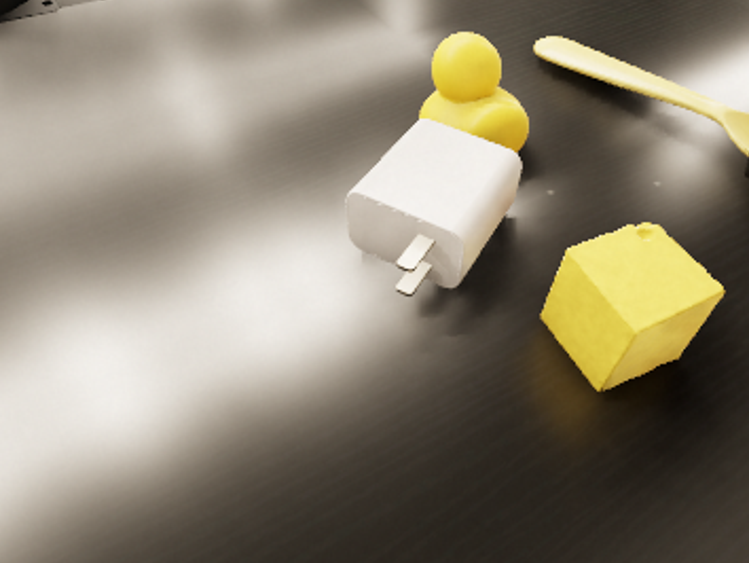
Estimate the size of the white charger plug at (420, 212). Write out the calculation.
Physical size ≈ 5.7 cm
Edge pixels: (388, 262), (472, 135)
Apparent size = √((472 − 388)² + (262 − 135)²) = 152 px
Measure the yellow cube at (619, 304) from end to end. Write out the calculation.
Physical size ≈ 4.8 cm
Edge pixels: (571, 357), (676, 245)
Apparent size = √((676 − 571)² + (357 − 245)²) = 154 px
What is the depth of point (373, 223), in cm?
20.2
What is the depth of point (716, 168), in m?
0.263
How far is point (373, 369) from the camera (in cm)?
18.8
